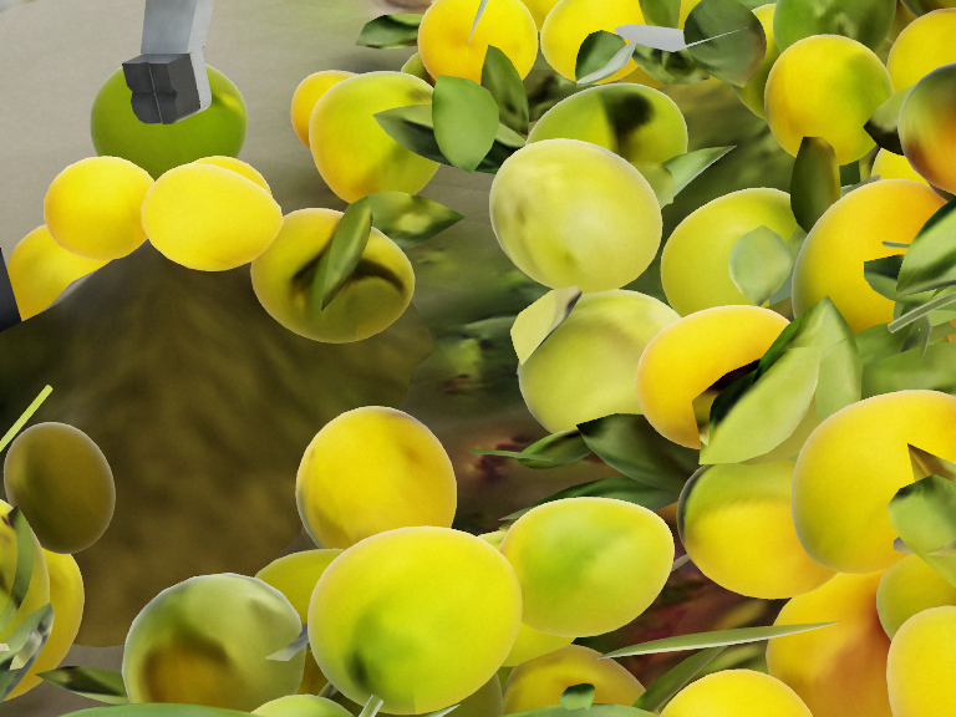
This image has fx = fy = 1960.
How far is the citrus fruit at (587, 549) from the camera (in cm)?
55.0
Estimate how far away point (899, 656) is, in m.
0.460
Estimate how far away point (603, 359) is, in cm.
64.5
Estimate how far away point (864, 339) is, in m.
0.556
